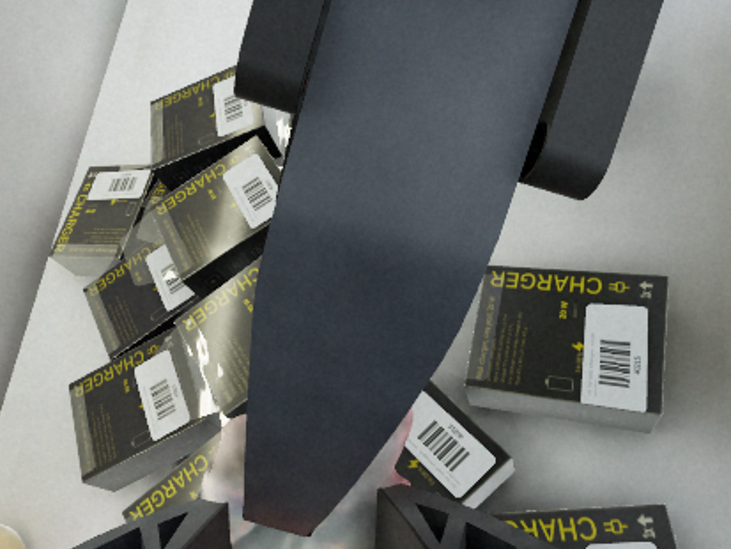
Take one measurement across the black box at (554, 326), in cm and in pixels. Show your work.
Actual span ≈ 8.0 cm
Endpoints: (549, 417), (558, 269)
Apparent span = sqrt((558 - 549)^2 + (417 - 269)^2) = 148 px
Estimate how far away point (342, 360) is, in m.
0.071
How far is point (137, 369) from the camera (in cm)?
38.5
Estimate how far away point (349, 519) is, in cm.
10.7
